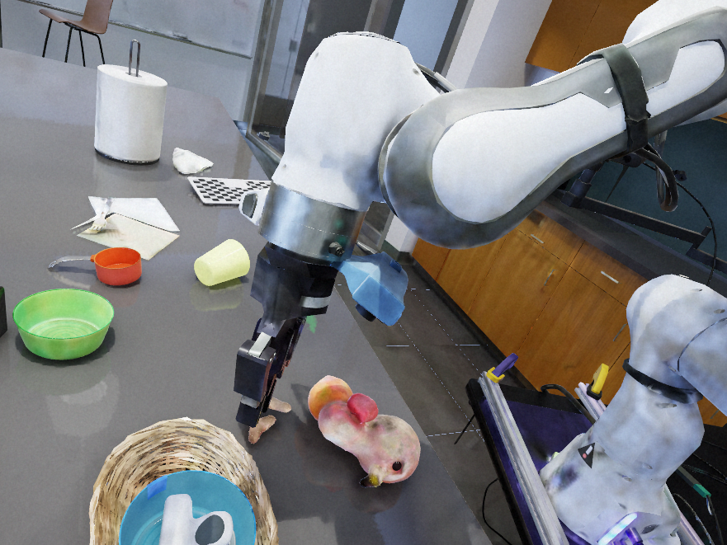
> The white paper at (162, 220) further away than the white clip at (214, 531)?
yes
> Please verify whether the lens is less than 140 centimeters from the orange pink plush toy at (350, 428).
yes
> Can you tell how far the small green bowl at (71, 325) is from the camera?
about 65.5 centimeters
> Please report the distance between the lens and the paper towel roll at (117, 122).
about 117.5 centimeters
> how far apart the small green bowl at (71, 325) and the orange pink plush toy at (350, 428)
about 43.8 centimeters
